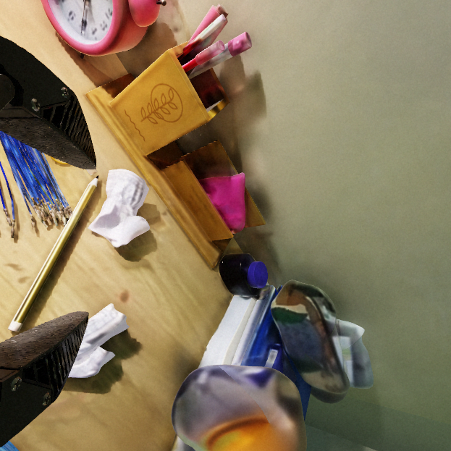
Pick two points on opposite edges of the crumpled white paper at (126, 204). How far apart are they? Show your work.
True size ≈ 8.1 cm
Opposite edges: (112, 245), (138, 175)
Size in pixels = √((138 - 112)² + (245 - 175)²) = 75 px
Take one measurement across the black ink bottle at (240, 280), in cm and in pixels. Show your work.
True size ≈ 6.7 cm
Opposite edges: (234, 253), (244, 296)
Size in pixels = √((244 - 234)² + (296 - 253)²) = 44 px
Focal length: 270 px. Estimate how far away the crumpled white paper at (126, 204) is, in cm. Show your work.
Depth = focal length · true size / size in pixels = 270 · 8.1 / 75 = 29.2 cm
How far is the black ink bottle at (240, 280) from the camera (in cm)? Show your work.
Depth = focal length · true size / size in pixels = 270 · 6.7 / 44 = 41.1 cm
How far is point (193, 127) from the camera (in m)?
0.281
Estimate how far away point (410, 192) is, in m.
0.283
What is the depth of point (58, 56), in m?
0.287
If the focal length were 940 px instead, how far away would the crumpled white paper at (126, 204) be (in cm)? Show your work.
Depth = focal length · true size / size in pixels = 940 · 8.1 / 75 = 101.5 cm
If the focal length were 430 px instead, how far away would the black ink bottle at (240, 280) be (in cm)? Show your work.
Depth = focal length · true size / size in pixels = 430 · 6.7 / 44 = 65.5 cm
